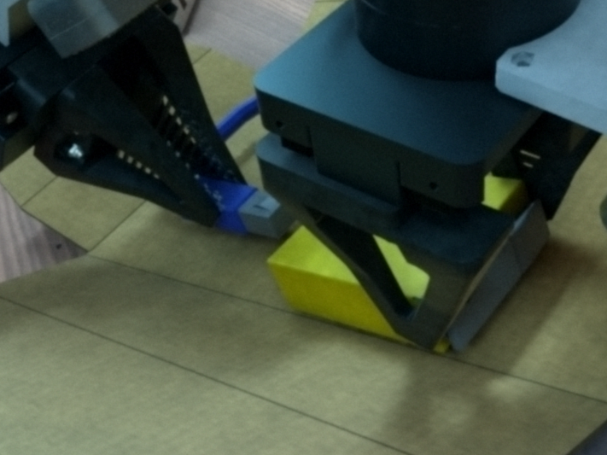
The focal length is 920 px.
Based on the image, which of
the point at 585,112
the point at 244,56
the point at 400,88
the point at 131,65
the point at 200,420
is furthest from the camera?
the point at 244,56

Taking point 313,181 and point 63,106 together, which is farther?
point 63,106

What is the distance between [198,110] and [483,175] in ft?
0.668

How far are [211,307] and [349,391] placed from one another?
0.093 metres

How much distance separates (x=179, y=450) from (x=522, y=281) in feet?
0.418

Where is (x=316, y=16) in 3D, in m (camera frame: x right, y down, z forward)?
(0.007, -0.117, 0.510)

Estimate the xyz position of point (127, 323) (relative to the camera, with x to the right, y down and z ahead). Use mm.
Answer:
(-65, 35, 344)

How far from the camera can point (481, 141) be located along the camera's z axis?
0.201m

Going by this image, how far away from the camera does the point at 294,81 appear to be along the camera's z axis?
8.88 inches

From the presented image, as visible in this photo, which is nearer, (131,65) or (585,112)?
(585,112)

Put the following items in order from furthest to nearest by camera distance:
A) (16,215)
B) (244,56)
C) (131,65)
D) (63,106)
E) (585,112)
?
(244,56) > (16,215) > (131,65) > (63,106) > (585,112)

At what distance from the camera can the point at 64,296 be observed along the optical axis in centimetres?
37.8

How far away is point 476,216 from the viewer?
0.223 meters

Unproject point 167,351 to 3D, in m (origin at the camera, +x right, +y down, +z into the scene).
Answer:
(-0.046, 0.042, 0.316)

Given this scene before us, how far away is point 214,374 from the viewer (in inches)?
11.60

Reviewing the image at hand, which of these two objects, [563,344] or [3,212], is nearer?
[563,344]

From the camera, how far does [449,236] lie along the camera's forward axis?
220 mm

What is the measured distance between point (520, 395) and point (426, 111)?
0.320 ft

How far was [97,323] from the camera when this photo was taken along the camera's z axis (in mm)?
346

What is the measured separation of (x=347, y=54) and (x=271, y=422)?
10.5cm

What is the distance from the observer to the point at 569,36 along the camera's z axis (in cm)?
21.1

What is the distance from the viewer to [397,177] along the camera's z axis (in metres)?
0.212

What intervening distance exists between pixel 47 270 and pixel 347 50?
0.230 metres
